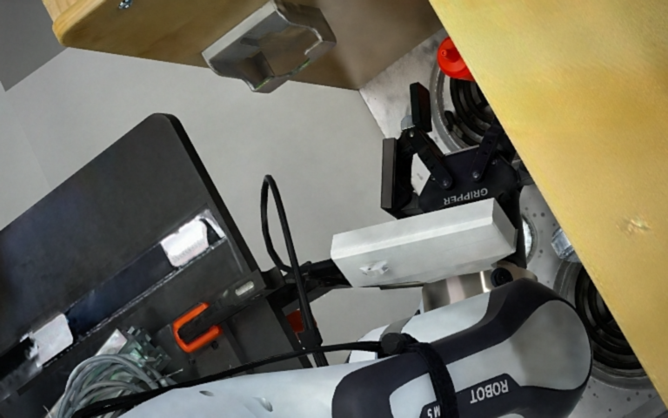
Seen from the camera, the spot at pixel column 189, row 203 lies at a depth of 5.8 feet.
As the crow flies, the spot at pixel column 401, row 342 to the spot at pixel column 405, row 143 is 1.2 feet.
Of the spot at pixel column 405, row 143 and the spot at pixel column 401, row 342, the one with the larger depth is the spot at pixel column 405, row 143.
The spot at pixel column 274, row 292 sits 5.7 feet from the camera.
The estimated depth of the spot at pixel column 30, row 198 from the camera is 8.8 feet.
